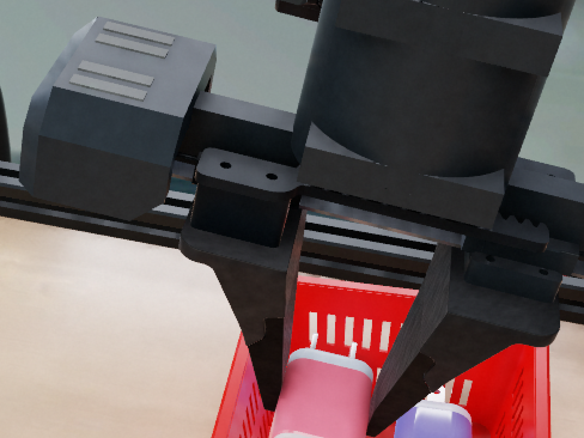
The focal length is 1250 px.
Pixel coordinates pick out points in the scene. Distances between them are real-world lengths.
The direct distance between the spot at pixel [448, 221] and the spot at pixel [152, 98] works out to 80 mm.
The scene depth at the spot at pixel [108, 128] is 306 mm.
As the crow flies, the spot at pixel [251, 327] to the spot at pixel [62, 189] is 65 mm.
The direct distance between the spot at pixel [342, 92] and the spot at pixel [108, 128] works out to 58 mm.
The estimated depth of the spot at pixel [342, 92] from the camera is 298 mm.
